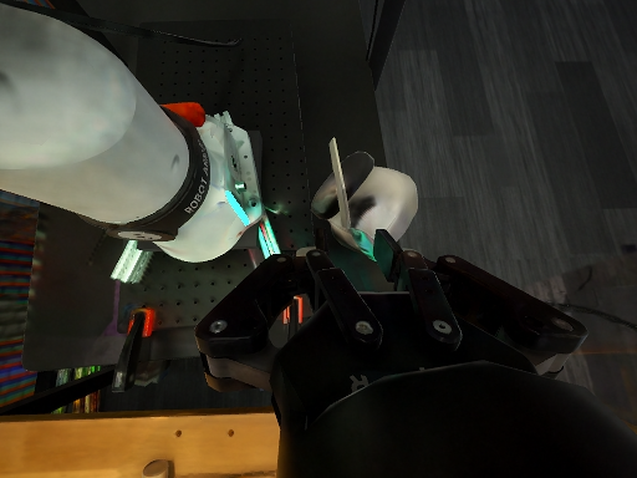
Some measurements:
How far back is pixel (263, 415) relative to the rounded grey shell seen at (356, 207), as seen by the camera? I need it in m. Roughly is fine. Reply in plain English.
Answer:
The range offset of pixel (263, 415) beyond the rounded grey shell seen at (356, 207) is 0.11 m.
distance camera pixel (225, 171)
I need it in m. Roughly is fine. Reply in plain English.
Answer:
The scene depth at pixel (225, 171) is 0.28 m.
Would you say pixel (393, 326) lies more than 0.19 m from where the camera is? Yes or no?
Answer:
no
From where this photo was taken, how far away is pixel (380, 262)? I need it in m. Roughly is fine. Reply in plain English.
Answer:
From the lens, pixel (380, 262) is about 0.16 m away.
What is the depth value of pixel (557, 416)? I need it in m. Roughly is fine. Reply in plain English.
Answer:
In camera coordinates, pixel (557, 416) has a depth of 0.03 m.
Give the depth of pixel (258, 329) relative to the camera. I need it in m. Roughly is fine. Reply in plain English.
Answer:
The camera is separated from pixel (258, 329) by 0.08 m.
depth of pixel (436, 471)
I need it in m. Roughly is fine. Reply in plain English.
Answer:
The camera sees pixel (436, 471) at a depth of 0.03 m.
